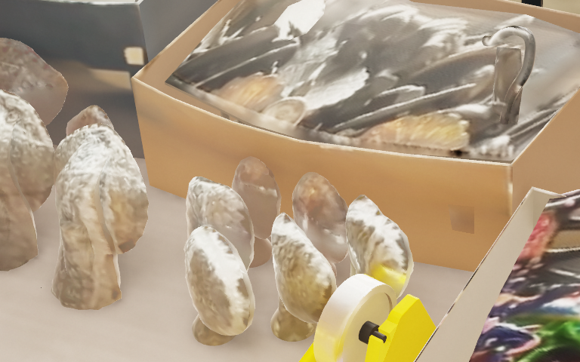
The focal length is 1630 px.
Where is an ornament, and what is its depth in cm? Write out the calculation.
Position in the image: (87, 224)
Opposite edges: (98, 309), (102, 123)
Apparent span = sqrt((102 - 98)^2 + (309 - 123)^2) = 186 px
True span: about 17.4 cm
Depth = focal length * true span / apparent span = 1630 * 17.4 / 186 = 152.5 cm
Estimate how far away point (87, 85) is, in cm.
161.1
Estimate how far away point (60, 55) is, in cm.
159.5
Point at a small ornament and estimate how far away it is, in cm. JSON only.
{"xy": [303, 276], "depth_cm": 138.5}
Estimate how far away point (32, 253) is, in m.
1.550
